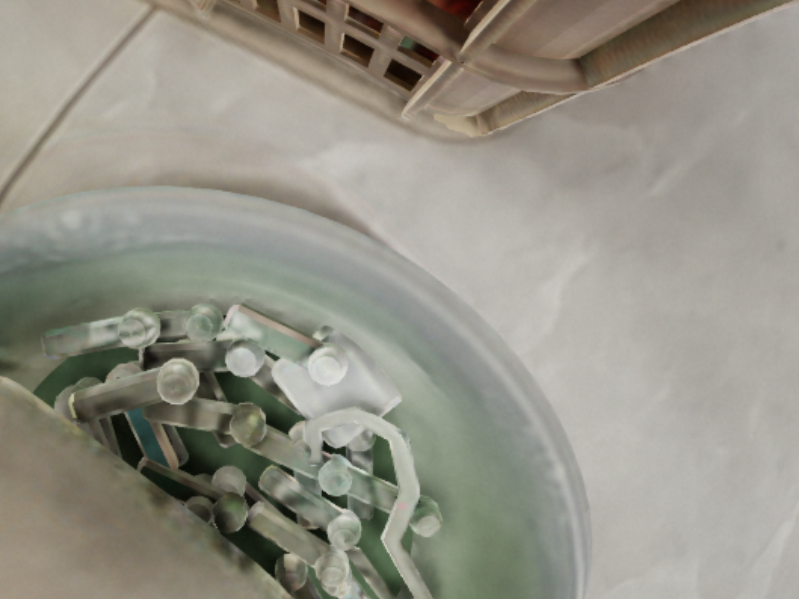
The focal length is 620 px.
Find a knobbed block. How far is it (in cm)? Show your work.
Location: (327, 571)
Edges: (252, 505), (345, 576)
Apparent span = sqrt((345 - 252)^2 + (576 - 505)^2) = 117 px
Actual span ≈ 4.7 cm
Distance = focal length * actual span / apparent span = 620 * 4.7 / 117 = 24.9 cm
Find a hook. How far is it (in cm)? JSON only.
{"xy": [411, 491], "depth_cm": 23.5}
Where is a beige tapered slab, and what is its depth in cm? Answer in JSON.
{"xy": [41, 542], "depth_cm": 17.4}
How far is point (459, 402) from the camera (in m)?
0.20
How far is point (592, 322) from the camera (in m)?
0.27
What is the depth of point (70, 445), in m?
0.17
